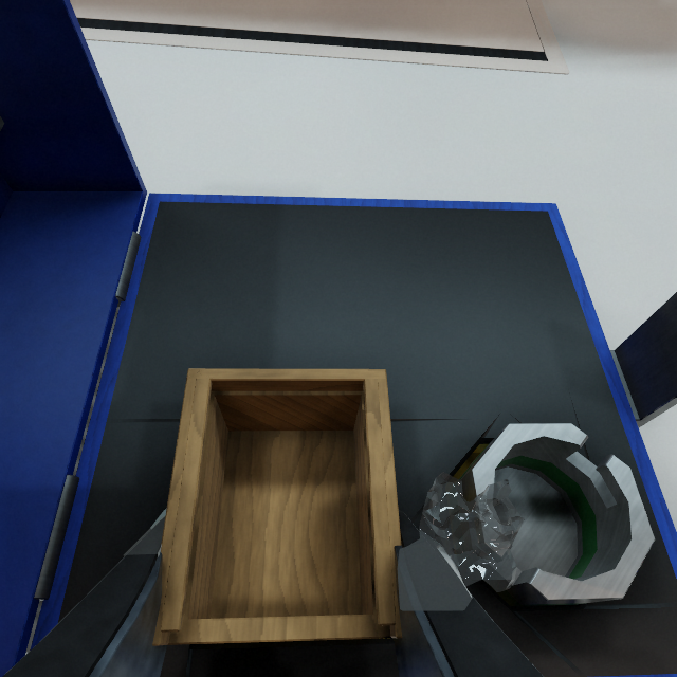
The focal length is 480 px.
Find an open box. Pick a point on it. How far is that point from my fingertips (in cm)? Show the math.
Where the fingertips would meet: at (285, 531), depth ≈ 10.5 cm
Open box: at (316, 562), depth ≈ 11.9 cm
Forward = object depth − fingertip depth = 11.9 − 10.5 = 1.4 cm
Right of the fingertips ≈ 0.6 cm
Down from the fingertips ≈ 1.3 cm
Straight-line distance = √(forward² + right² + down²) = √(1.4² + 0.6² + 1.3²) = 2.0 cm
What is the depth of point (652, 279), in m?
0.246
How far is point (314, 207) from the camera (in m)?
0.195
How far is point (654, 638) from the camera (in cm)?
12.2
